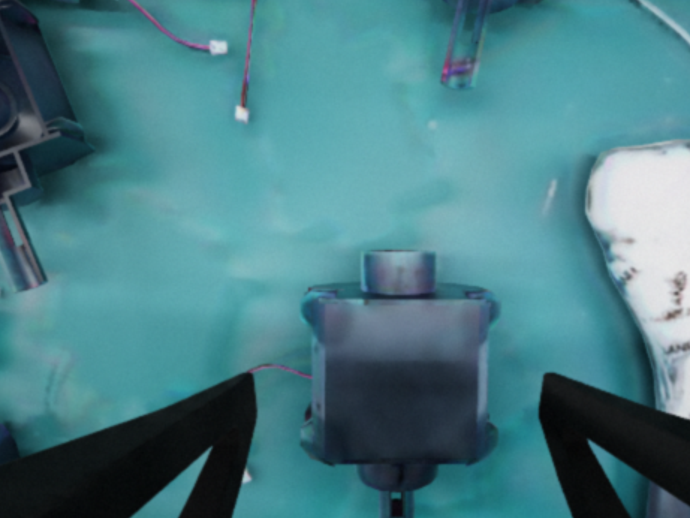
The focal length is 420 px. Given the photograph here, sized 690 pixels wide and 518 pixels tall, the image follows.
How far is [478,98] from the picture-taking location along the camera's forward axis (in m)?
0.184

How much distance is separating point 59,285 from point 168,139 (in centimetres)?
8.3

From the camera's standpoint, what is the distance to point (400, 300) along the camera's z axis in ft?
0.447

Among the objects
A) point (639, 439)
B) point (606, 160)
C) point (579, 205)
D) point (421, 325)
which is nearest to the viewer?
point (639, 439)

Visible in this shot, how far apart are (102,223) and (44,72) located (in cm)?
6.3

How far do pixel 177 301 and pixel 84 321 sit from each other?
4.3 centimetres

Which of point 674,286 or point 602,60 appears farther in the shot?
point 602,60

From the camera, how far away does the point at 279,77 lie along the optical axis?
19.0cm

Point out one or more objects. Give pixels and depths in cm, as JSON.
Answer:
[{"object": "open black housing", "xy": [6, 110], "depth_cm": 18.2}, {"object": "covered black housing", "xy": [374, 416], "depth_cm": 13.9}]

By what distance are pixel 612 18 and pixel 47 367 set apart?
29.8cm

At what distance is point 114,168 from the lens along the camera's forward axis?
0.198 meters

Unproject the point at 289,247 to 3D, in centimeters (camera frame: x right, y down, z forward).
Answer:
(-2.4, -0.5, 19.4)

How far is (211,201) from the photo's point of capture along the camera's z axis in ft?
0.641

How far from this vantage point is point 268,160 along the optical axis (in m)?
0.192

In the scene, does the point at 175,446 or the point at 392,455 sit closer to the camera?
the point at 175,446

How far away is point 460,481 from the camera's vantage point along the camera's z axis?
19.4 centimetres

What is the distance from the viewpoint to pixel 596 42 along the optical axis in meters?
0.179

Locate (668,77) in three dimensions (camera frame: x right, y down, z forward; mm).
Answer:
(143, -80, 178)
